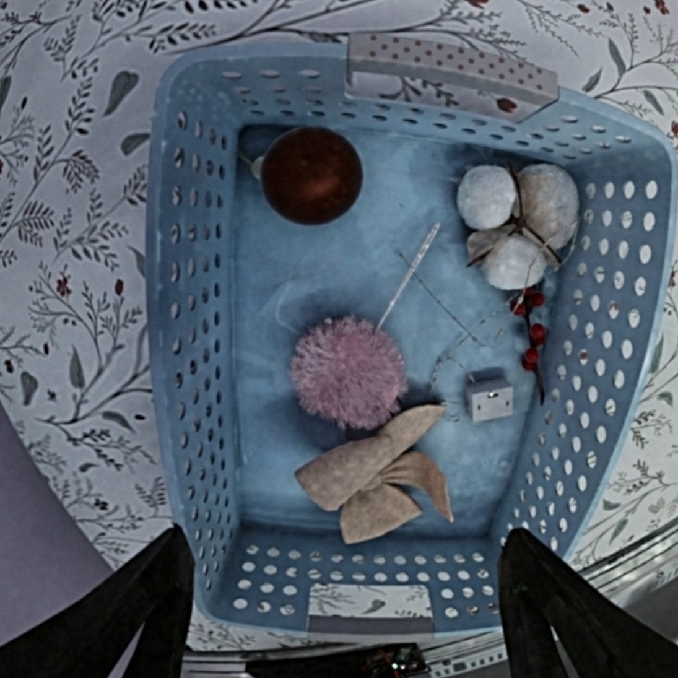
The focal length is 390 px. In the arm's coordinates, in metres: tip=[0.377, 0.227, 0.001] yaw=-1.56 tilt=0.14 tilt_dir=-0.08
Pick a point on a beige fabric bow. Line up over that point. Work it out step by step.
Beige fabric bow: at (362, 460)
Going straight down, the gripper lands at: (345, 395)
Error right in the image ~ 0.009 m
Error up in the image ~ -0.035 m
Image right, in the arm's axes = (cos(yaw), sin(yaw)) = (cos(-1.56), sin(-1.56)) = (0.011, -1.000)
Image up, in the arm's axes = (-sin(yaw), cos(yaw)) = (1.000, 0.011)
Move = error right * image right + error up * image up = 0.009 * (0.011, -1.000) + (-0.035) * (1.000, 0.011) = (-0.035, -0.009) m
New position = tip + move = (0.377, 0.227) + (-0.035, -0.009) = (0.342, 0.218) m
Distance to move = sqrt((-0.035)**2 + (-0.009)**2) = 0.036 m
Lined up before the move (within 0.02 m)? 0.036 >= 0.02, so no
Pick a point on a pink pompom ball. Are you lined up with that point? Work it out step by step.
Pink pompom ball: at (330, 379)
Going straight down, the gripper lands at: (345, 395)
Error right in the image ~ -0.007 m
Error up in the image ~ 0.007 m
Image right, in the arm's axes = (cos(yaw), sin(yaw)) = (cos(-1.56), sin(-1.56)) = (0.011, -1.000)
Image up, in the arm's axes = (-sin(yaw), cos(yaw)) = (1.000, 0.011)
Move = error right * image right + error up * image up = -0.007 * (0.011, -1.000) + 0.007 * (1.000, 0.011) = (0.007, 0.007) m
New position = tip + move = (0.377, 0.227) + (0.007, 0.007) = (0.384, 0.234) m
Distance to move = sqrt(0.007**2 + 0.007**2) = 0.010 m
Lined up (within 0.02 m)? 0.010 < 0.02, so yes
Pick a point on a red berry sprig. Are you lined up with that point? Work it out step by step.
Red berry sprig: at (537, 335)
Going straight down, the gripper lands at: (345, 395)
Error right in the image ~ 0.106 m
Error up in the image ~ 0.023 m
Image right, in the arm's axes = (cos(yaw), sin(yaw)) = (cos(-1.56), sin(-1.56)) = (0.011, -1.000)
Image up, in the arm's axes = (-sin(yaw), cos(yaw)) = (1.000, 0.011)
Move = error right * image right + error up * image up = 0.106 * (0.011, -1.000) + 0.023 * (1.000, 0.011) = (0.024, -0.106) m
New position = tip + move = (0.377, 0.227) + (0.024, -0.106) = (0.401, 0.121) m
Distance to move = sqrt(0.024**2 + (-0.106)**2) = 0.109 m
Lined up (within 0.02 m)? 0.109 >= 0.02, so no
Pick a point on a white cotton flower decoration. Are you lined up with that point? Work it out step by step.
White cotton flower decoration: at (510, 205)
Going straight down, the gripper lands at: (345, 395)
Error right in the image ~ 0.082 m
Error up in the image ~ 0.091 m
Image right, in the arm's axes = (cos(yaw), sin(yaw)) = (cos(-1.56), sin(-1.56)) = (0.011, -1.000)
Image up, in the arm's axes = (-sin(yaw), cos(yaw)) = (1.000, 0.011)
Move = error right * image right + error up * image up = 0.082 * (0.011, -1.000) + 0.091 * (1.000, 0.011) = (0.092, -0.081) m
New position = tip + move = (0.377, 0.227) + (0.092, -0.081) = (0.469, 0.146) m
Distance to move = sqrt(0.092**2 + (-0.081)**2) = 0.123 m
Lined up (within 0.02 m)? 0.123 >= 0.02, so no
